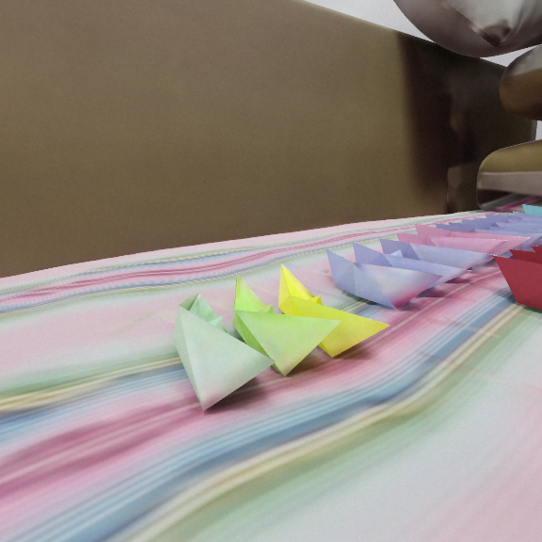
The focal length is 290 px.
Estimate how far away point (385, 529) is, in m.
0.065
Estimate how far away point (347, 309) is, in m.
0.179
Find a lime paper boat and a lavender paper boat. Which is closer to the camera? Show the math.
Lime paper boat: pixel (299, 341), depth ≈ 11.7 cm
Lavender paper boat: pixel (393, 294), depth ≈ 17.0 cm
Comparison: 11.7 < 17.0
Closer: lime paper boat
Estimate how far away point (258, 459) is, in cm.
8.2
